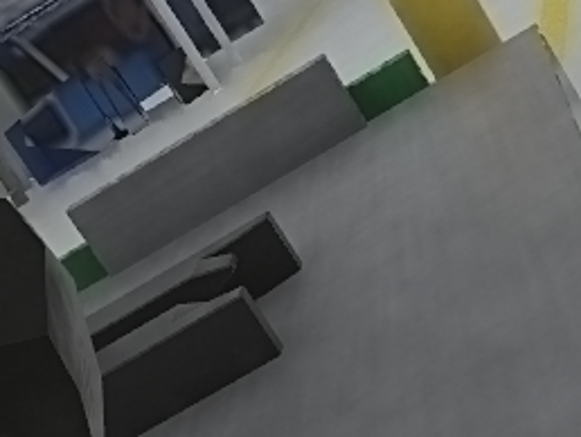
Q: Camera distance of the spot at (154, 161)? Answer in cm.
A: 29.1 cm
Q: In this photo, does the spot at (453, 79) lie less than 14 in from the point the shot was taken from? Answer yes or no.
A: yes
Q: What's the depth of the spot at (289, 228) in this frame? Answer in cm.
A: 24.9 cm
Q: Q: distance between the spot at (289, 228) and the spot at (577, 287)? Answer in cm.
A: 10.0 cm
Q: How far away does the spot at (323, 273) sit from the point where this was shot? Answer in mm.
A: 213 mm
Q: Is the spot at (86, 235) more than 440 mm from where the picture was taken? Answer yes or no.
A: no
